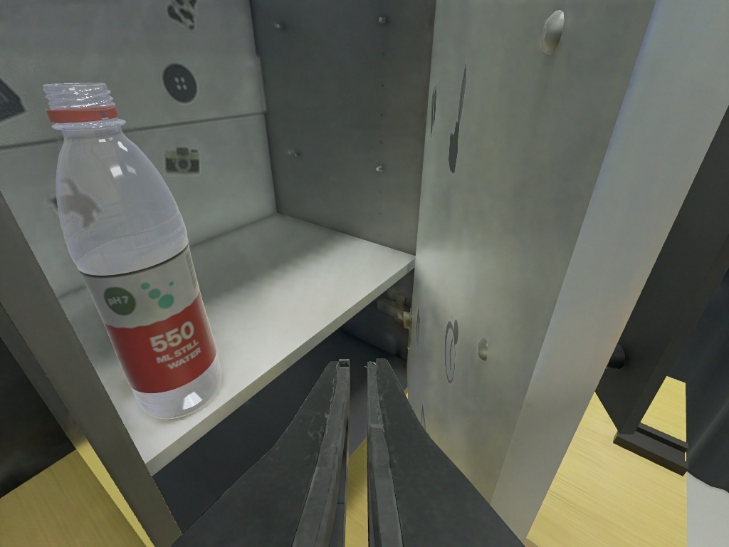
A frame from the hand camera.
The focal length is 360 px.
Prompt: How far into the scene is the clear plastic water bottle seen at (x=129, y=208), counting from the camera? Give it in inches.
Response: 7.6 inches.

Prompt: In this image, which is closer: the surface at (x=374, y=37) or the surface at (x=290, y=35)?
Response: The surface at (x=374, y=37).

Prompt: In the actual world, the surface at (x=290, y=35) is how far from the surface at (x=462, y=183)? Give it in inches.
Response: 16.2 inches.

Prompt: Which is more close to camera, the surface at (x=305, y=51) or the surface at (x=124, y=452)?
Response: The surface at (x=124, y=452).

Prompt: the surface at (x=462, y=183) vs the surface at (x=149, y=105), which is further away
Response: The surface at (x=149, y=105).

Prompt: Camera-to-surface at (x=312, y=58) range? Give it in inches.
Response: 18.1 inches.

Prompt: How far do you reckon the surface at (x=374, y=37) is from the clear plastic water bottle seen at (x=129, y=208)? Give it in inches.
Response: 13.2 inches.

